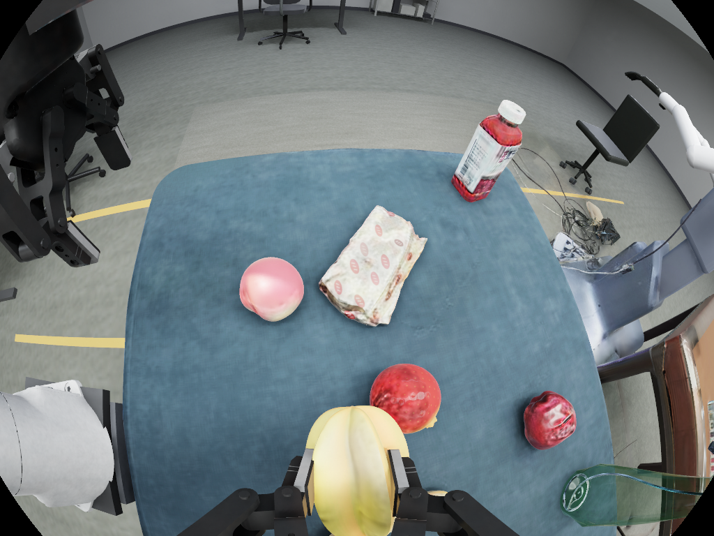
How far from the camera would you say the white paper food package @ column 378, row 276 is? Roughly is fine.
34 centimetres
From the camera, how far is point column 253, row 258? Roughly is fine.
36 centimetres
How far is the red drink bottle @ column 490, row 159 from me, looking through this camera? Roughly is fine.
38 centimetres
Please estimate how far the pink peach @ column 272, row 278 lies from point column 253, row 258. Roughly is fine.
10 centimetres
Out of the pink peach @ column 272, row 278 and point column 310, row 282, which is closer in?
The pink peach @ column 272, row 278
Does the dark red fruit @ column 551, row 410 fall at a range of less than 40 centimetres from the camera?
Yep
